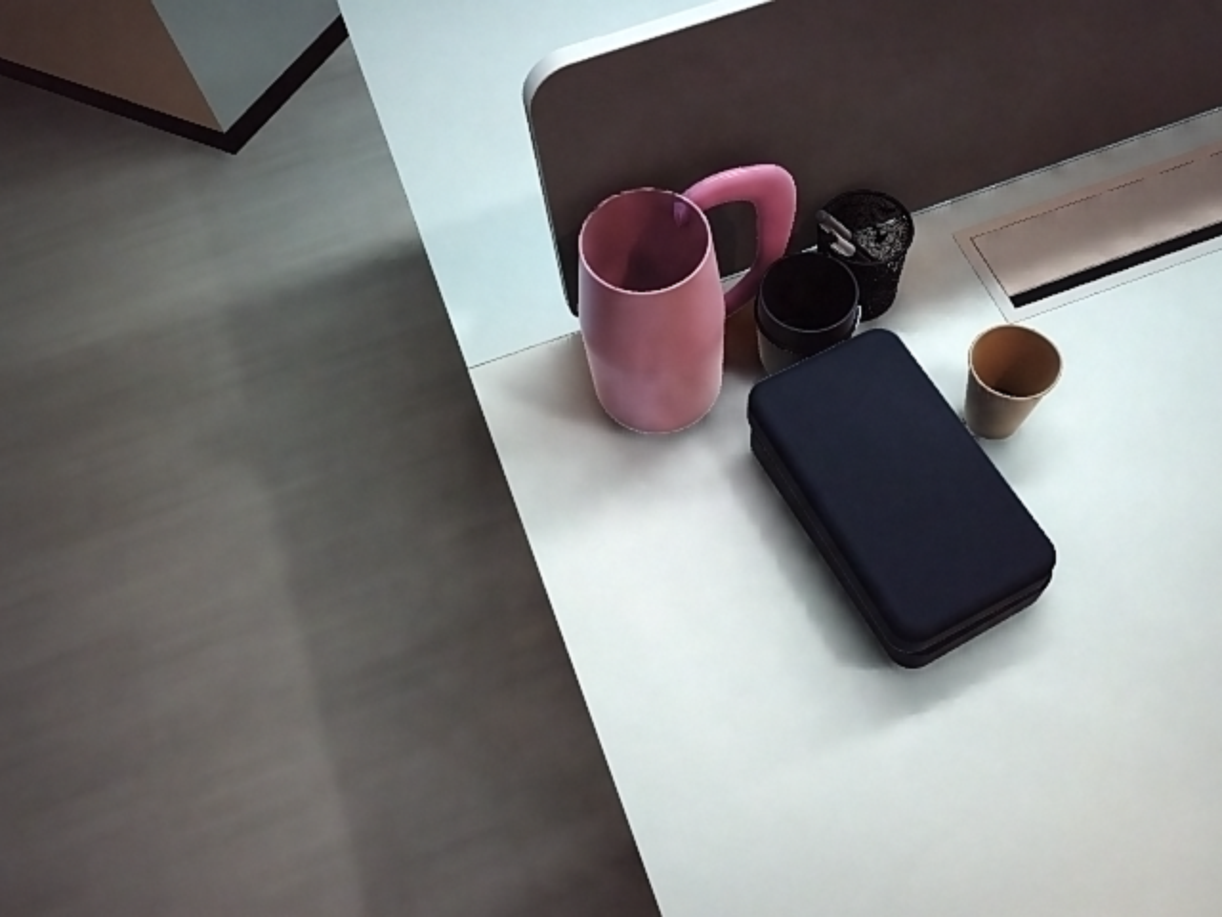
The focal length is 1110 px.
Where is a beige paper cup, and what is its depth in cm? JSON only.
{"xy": [1011, 392], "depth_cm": 102.7}
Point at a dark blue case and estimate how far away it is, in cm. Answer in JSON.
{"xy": [932, 505], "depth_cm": 89.4}
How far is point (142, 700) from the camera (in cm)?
171.8
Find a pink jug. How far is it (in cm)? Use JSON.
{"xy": [678, 333], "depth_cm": 89.2}
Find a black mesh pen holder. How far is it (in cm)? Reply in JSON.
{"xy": [871, 300], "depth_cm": 108.8}
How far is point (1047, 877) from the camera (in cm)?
84.4
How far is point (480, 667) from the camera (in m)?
1.71
